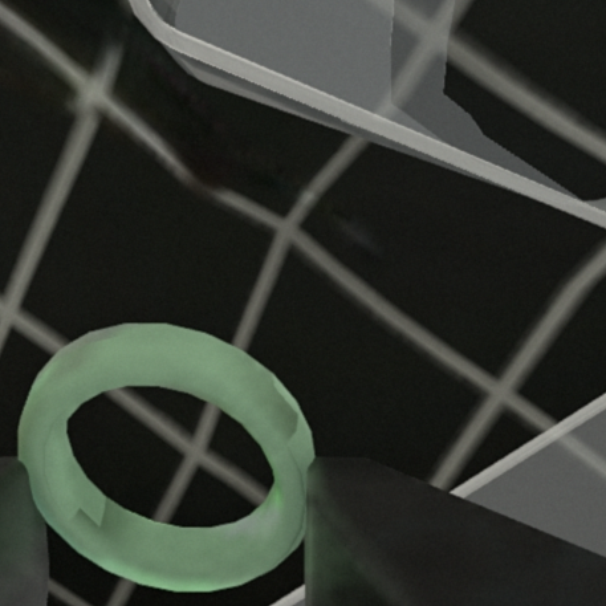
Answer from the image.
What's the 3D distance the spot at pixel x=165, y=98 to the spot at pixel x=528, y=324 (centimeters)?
5.3cm
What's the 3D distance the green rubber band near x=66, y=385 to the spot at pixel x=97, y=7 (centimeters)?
7.1cm
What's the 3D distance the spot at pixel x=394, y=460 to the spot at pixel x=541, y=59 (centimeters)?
5.9cm
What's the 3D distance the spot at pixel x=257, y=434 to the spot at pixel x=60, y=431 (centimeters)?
1.2cm
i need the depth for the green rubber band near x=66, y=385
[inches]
2.7in
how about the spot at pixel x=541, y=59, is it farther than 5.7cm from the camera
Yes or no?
yes
